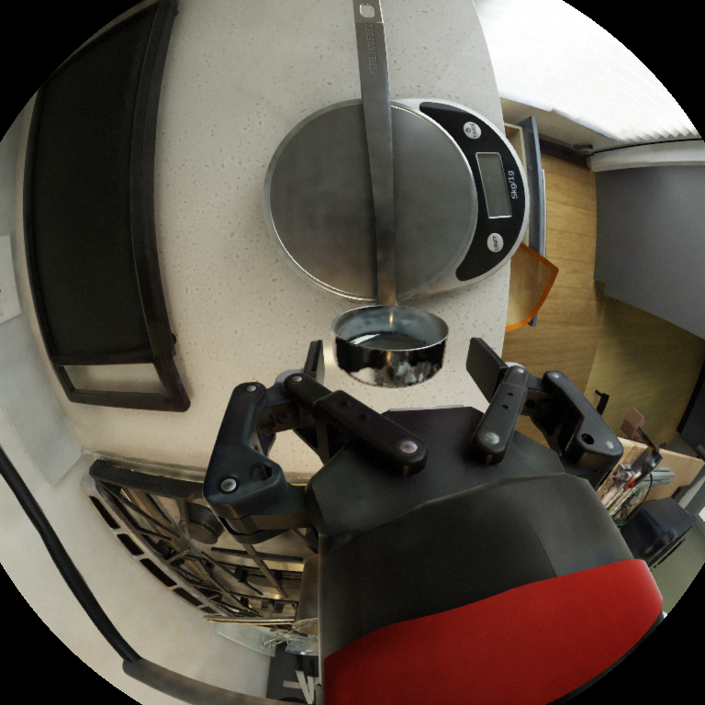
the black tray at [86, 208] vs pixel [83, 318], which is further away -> Pixel [83, 318].
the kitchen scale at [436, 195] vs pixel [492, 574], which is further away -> The kitchen scale at [436, 195].
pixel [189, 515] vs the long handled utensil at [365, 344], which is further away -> Pixel [189, 515].
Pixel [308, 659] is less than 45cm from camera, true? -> No.
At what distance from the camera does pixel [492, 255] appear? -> 190mm.
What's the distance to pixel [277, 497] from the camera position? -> 69mm.
